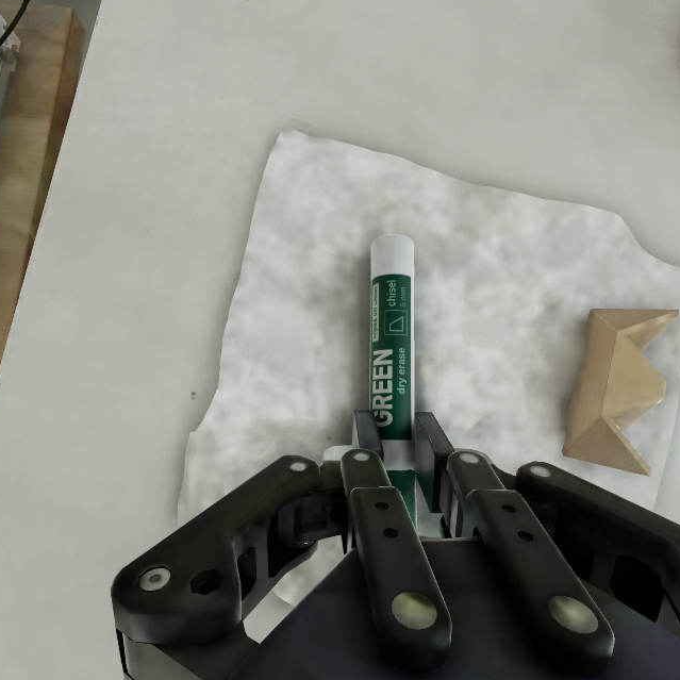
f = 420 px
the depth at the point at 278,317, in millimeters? approximately 171 millimeters
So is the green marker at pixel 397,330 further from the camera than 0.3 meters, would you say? no
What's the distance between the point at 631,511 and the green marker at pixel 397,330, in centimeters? approximately 8.9 centimeters
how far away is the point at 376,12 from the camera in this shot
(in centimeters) approximately 21.8 centimeters
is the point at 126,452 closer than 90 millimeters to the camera no
